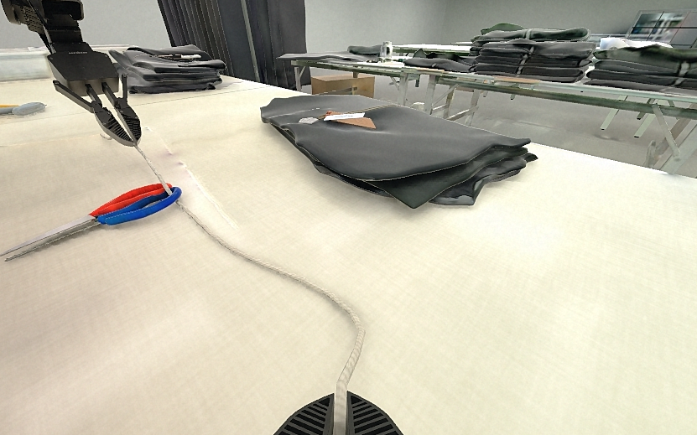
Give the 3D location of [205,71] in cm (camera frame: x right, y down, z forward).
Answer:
(-62.0, -64.5, 115.4)

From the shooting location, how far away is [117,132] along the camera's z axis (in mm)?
475

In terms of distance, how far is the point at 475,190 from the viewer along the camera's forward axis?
16.03 inches

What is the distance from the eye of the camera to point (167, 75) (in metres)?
1.094

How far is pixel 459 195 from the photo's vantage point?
39.7 cm

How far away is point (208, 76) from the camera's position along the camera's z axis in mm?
1157

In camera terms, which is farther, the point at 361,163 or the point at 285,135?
the point at 285,135

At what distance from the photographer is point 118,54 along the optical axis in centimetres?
125.6

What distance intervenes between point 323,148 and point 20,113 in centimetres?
104.7

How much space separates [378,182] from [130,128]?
476 mm

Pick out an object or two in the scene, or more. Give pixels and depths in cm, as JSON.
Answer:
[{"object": "folded dark garment", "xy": [365, 151], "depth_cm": 44.4}, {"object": "grey tagging gun", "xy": [24, 108], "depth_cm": 81.4}, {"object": "folded black garment", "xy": [151, 77], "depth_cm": 108.0}, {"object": "cord", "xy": [341, 401], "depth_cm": 11.3}]

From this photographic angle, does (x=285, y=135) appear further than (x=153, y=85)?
No

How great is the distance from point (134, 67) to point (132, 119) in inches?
40.25

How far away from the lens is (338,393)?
4.69 inches

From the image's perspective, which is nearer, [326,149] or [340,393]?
[340,393]

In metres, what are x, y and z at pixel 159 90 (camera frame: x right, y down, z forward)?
(-0.790, -0.537, 1.105)

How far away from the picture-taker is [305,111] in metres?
0.673

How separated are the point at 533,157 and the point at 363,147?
1.212 ft
